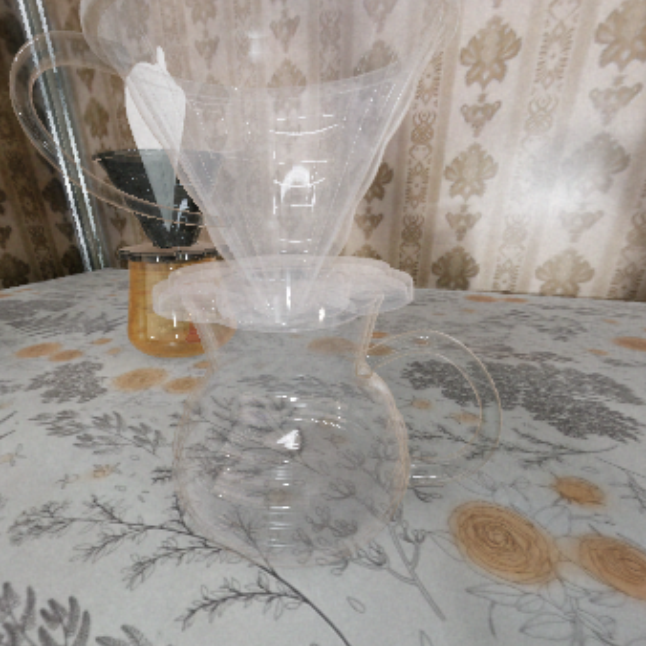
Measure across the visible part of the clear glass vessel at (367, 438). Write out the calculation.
True size ≈ 12.4 cm
Edge pixels: (172, 449), (500, 431)
Size in the image = √((500 - 172)² + (449 - 431)²) = 328 px
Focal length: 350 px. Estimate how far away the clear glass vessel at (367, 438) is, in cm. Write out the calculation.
Depth = focal length × true size / size in the image = 350 × 12.4 / 328 = 13.2 cm
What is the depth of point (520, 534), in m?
0.147
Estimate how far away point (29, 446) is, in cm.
21.2
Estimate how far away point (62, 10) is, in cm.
65.2
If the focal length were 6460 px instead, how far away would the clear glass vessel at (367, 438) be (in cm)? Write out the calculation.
Depth = focal length × true size / size in the image = 6460 × 12.4 / 328 = 244.2 cm
